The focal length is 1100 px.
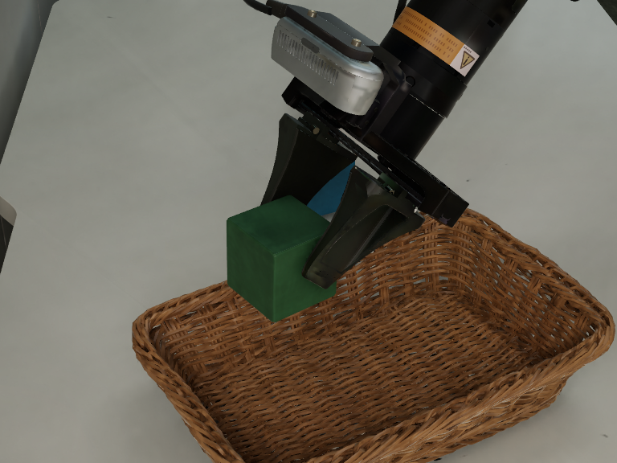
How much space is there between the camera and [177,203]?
3.265ft

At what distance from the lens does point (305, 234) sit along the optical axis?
647 mm

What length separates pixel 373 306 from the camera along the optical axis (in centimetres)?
84.6

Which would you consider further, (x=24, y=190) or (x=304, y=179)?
(x=24, y=190)

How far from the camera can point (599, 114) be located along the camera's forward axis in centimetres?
114.6

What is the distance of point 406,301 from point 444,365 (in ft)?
0.272

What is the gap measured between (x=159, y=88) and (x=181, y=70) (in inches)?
1.94

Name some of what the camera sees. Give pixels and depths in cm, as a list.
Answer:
- basket (542, 367): 71.2 cm
- green cube (275, 263): 63.1 cm

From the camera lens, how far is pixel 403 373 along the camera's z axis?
0.783 meters

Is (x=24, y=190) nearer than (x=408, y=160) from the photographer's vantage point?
No

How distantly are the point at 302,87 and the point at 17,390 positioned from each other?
0.302 m

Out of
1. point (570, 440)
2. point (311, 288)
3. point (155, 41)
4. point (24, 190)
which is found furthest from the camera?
point (155, 41)

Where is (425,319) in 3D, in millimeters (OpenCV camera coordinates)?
(89, 67, 833)

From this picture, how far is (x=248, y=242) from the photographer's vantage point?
64.7 cm

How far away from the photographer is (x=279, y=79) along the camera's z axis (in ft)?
3.978

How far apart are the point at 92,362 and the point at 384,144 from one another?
31.3 centimetres

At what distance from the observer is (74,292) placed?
2.890 feet

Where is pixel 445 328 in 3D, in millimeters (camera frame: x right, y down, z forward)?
(103, 73, 824)
